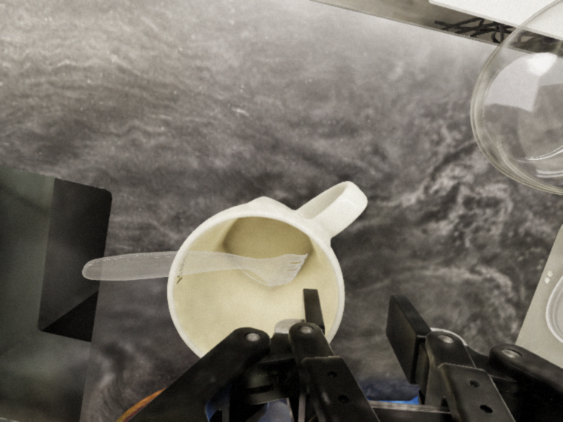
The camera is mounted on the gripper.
Does the point at <398, 184> sit beyond the 10 centimetres mark from the camera? Return a boolean.
true

Does the point at <26, 297> sit beyond the 80 centimetres mark from the camera? Return a boolean.
false

Does the point at <198, 239> sit beyond the 9.9 centimetres mark from the camera? Return a boolean.
true

Does the clear plastic utensil at <124, 267> sit beyond the 8 centimetres mark from the camera? Return a boolean.
true

